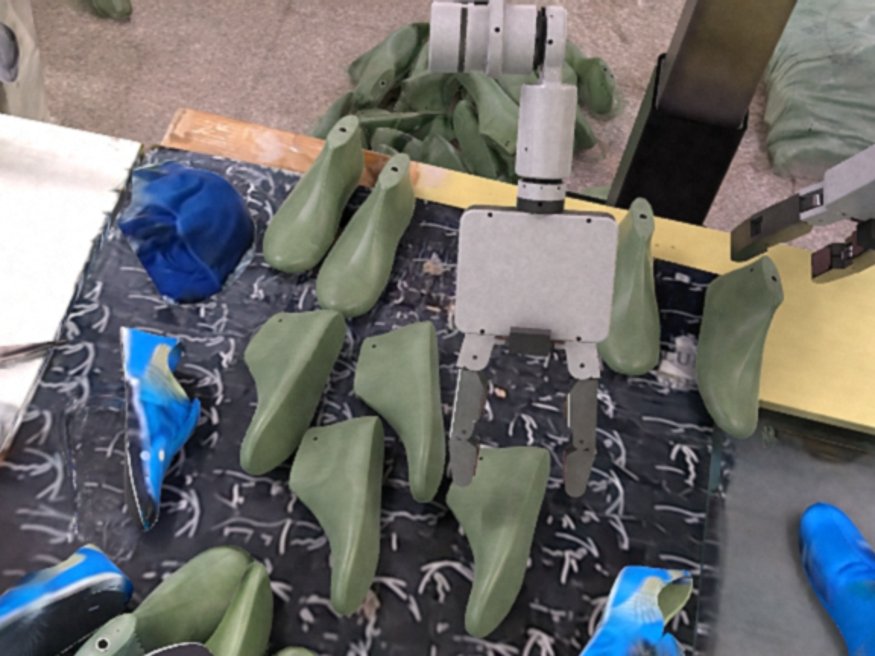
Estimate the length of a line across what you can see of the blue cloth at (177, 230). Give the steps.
True size ≈ 16.2 cm
Edge pixels: (136, 256), (239, 192)
Size in the image = √((239 - 136)² + (256 - 192)²) = 121 px
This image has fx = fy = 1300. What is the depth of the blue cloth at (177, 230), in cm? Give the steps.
Depth = focal length × true size / size in the image = 1300 × 16.2 / 121 = 174.0 cm
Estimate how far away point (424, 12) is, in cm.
322.1
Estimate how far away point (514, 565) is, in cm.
139.7
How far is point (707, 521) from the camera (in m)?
1.578
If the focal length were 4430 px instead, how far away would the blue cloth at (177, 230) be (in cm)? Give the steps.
Depth = focal length × true size / size in the image = 4430 × 16.2 / 121 = 593.1 cm
